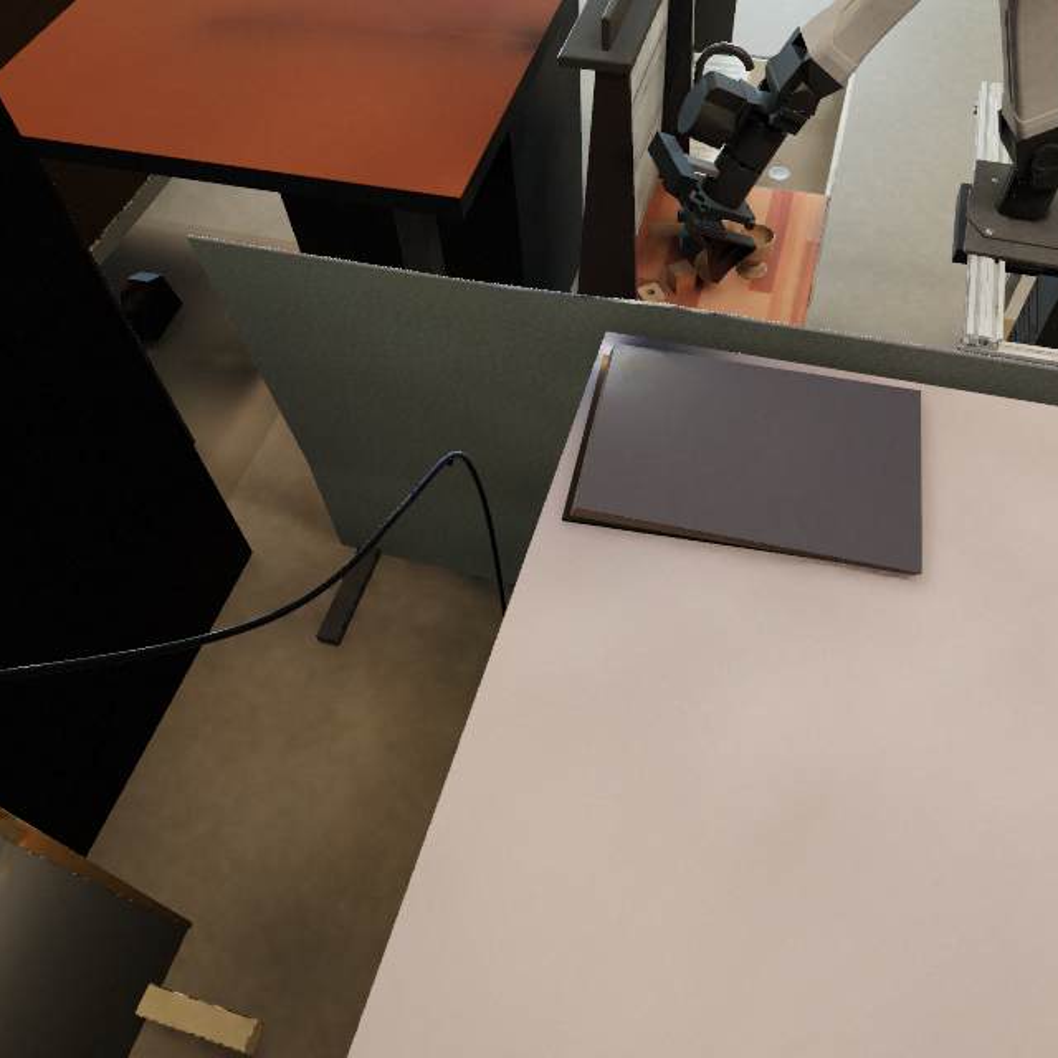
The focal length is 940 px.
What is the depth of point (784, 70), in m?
1.040
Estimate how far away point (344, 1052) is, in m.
1.250
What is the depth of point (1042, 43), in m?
1.013
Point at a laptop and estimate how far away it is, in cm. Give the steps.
Position in the image: (865, 450)
Edges: (583, 431), (922, 483)
Span in the image = sqrt((922 - 583)**2 + (483 - 431)**2) = 343 px
Physical span ~ 31.0 cm
Depth = focal length * physical span / span in the image = 940 * 31.0 / 343 = 85.0 cm
